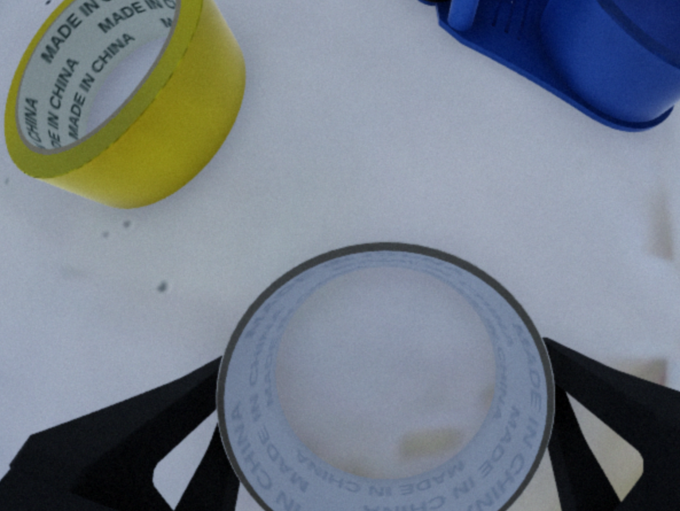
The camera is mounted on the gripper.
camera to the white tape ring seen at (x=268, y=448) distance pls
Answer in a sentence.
The camera sees the white tape ring seen at (x=268, y=448) at a depth of 10.3 centimetres.
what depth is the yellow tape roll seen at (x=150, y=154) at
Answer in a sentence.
The yellow tape roll seen at (x=150, y=154) is at a depth of 11.3 centimetres.
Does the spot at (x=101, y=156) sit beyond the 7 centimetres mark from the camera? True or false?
True.
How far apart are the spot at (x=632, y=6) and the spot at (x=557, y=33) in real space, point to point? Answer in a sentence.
The spot at (x=632, y=6) and the spot at (x=557, y=33) are 6.4 centimetres apart.
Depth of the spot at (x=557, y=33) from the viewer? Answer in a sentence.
From where the picture was taken, the spot at (x=557, y=33) is about 11.3 centimetres away.
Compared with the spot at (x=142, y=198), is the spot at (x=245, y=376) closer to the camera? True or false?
True.
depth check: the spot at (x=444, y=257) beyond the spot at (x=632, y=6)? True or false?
False.
